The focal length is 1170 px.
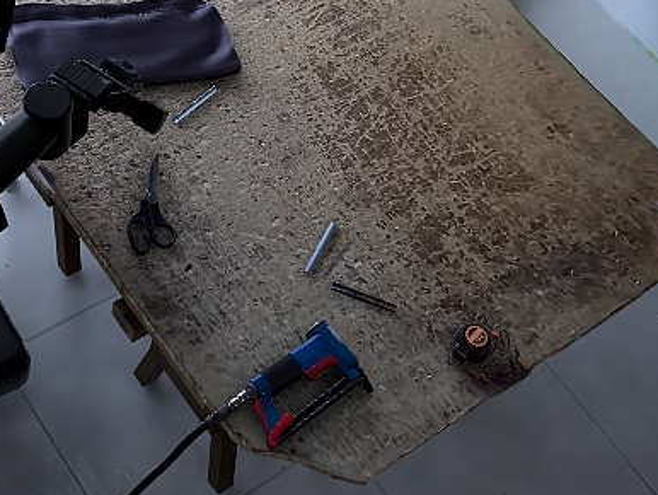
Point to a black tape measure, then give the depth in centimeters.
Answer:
[473, 347], 200.5 centimeters

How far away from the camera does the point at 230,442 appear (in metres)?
2.56

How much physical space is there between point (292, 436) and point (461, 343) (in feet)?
1.14

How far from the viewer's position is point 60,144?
6.123 ft

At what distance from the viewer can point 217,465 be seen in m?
2.62

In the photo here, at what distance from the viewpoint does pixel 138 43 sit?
2.23 m

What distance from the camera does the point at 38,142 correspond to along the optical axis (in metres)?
1.80

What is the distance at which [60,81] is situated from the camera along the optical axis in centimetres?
186.8

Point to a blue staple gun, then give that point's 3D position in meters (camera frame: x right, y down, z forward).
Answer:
(312,359), at (-0.027, 0.184, 1.928)

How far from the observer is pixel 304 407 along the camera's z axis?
1.89m

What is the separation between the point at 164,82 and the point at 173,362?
55.2cm

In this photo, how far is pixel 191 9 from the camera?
2310 mm

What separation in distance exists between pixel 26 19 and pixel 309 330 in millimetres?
822

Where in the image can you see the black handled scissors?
(149, 205)

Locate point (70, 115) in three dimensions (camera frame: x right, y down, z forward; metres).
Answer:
(-0.408, -0.209, 1.835)

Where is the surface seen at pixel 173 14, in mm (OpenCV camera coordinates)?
(-306, -457, 2288)
